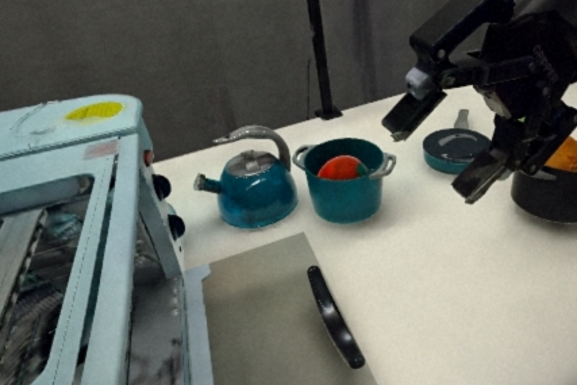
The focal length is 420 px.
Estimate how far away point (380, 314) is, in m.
0.461
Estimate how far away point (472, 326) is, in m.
0.439
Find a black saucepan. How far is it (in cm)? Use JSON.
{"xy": [546, 203], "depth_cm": 52.3}
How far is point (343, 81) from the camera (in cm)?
144.2
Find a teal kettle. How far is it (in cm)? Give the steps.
Position in the image: (234, 206)
Edges: (194, 189), (290, 168)
Size in the image = √((290 - 194)² + (189 - 168)²) = 98 px
True size ≈ 14.0 cm
Depth = focal length · true size / size in the image = 420 · 14.0 / 98 = 60.0 cm
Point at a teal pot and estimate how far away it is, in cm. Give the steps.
Position in the image: (339, 208)
Edges: (308, 187), (391, 172)
Size in the image = √((391 - 308)² + (187 - 172)²) = 84 px
True size ≈ 12.0 cm
Depth = focal length · true size / size in the image = 420 · 12.0 / 84 = 60.0 cm
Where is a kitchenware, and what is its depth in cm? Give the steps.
Position in the image: (246, 164)
Edges: (228, 163), (273, 163)
Size in the image = 273 - 228 = 45 px
True size ≈ 6.9 cm
Depth = focal length · true size / size in the image = 420 · 6.9 / 45 = 64.4 cm
